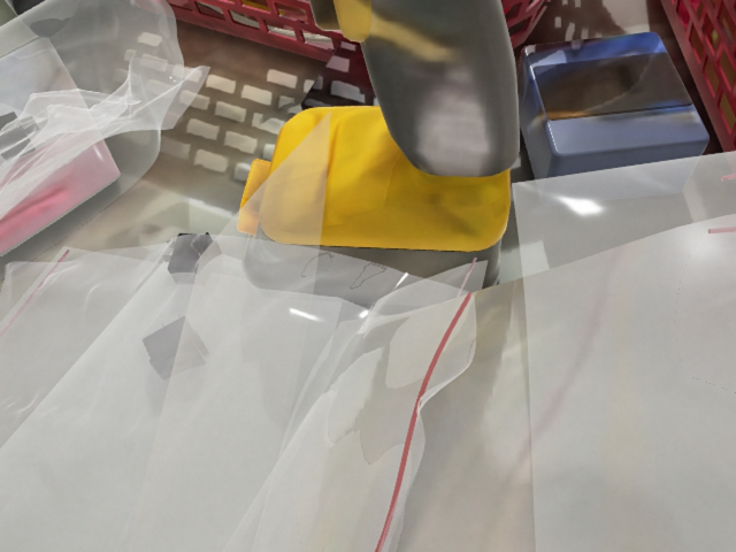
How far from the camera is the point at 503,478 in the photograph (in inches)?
5.95

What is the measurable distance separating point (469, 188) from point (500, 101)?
0.109 feet

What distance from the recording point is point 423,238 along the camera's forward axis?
0.198 metres

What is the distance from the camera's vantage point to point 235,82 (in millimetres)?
322

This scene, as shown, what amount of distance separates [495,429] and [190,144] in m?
0.213

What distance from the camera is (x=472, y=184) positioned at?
0.194m

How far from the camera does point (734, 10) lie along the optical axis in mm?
236

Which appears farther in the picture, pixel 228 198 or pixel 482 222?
pixel 228 198

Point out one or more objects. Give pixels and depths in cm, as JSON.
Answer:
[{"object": "clear plastic bag", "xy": [153, 104], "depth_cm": 23.7}, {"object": "red basket", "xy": [681, 24], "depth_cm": 29.5}]

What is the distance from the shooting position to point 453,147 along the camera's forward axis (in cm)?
17.9

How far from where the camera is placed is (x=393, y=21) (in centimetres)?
14.8

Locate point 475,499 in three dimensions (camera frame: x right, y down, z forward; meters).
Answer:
(0.027, 0.056, 0.152)

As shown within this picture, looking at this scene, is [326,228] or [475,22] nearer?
[475,22]

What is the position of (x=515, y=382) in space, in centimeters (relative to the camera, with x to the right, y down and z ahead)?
(4.1, 3.0, 16.9)

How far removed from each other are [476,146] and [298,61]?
181 mm

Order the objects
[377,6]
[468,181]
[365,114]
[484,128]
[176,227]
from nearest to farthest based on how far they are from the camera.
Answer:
[377,6]
[484,128]
[468,181]
[365,114]
[176,227]

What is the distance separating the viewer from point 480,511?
14.9 cm

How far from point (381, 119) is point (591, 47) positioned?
11.3cm
